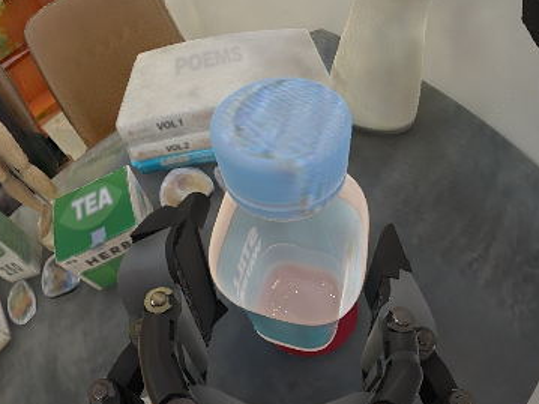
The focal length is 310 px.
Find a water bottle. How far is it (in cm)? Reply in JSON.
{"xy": [292, 278], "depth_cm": 8.3}
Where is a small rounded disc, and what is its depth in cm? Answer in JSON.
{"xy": [24, 295], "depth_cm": 25.6}
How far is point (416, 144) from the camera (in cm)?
35.9
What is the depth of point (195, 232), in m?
0.10
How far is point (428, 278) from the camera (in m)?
0.27
